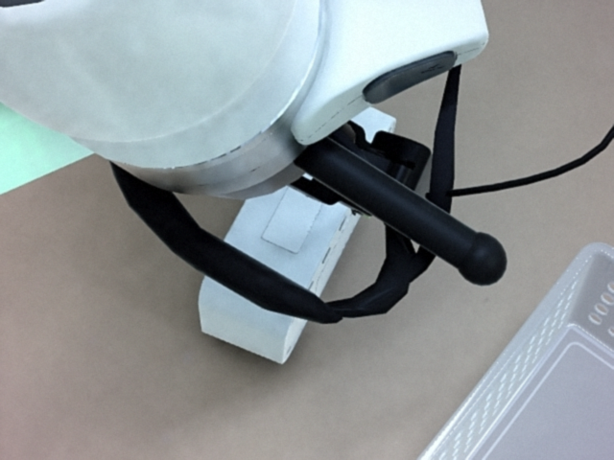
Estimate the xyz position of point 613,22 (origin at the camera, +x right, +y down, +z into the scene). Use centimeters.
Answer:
(18.6, -12.6, 69.0)

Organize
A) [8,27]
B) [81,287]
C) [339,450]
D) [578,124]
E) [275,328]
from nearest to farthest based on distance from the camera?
1. [8,27]
2. [275,328]
3. [339,450]
4. [81,287]
5. [578,124]

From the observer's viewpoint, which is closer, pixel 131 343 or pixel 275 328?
pixel 275 328

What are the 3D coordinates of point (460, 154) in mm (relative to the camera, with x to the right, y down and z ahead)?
(88, -43, 651)

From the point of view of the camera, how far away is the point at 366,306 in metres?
0.380

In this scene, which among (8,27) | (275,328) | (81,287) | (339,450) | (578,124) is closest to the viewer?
(8,27)

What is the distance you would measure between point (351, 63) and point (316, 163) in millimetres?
43

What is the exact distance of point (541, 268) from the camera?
0.620 meters

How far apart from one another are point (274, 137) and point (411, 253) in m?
0.074

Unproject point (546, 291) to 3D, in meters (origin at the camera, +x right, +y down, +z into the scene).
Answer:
(0.129, 0.033, 0.614)

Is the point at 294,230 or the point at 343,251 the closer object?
the point at 294,230

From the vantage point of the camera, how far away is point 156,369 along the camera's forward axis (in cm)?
59.7

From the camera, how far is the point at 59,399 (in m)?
0.590

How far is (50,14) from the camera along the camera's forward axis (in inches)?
8.27

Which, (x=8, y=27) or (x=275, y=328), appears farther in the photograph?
(x=275, y=328)

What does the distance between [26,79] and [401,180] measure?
8.49 inches

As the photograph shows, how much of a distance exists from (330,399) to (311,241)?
0.091 metres

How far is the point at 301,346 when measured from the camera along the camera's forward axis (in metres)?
0.602

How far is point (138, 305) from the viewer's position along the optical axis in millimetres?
613

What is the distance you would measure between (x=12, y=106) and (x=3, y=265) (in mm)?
379

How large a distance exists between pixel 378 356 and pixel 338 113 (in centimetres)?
27.6

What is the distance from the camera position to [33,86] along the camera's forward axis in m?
0.236

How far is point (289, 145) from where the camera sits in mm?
345
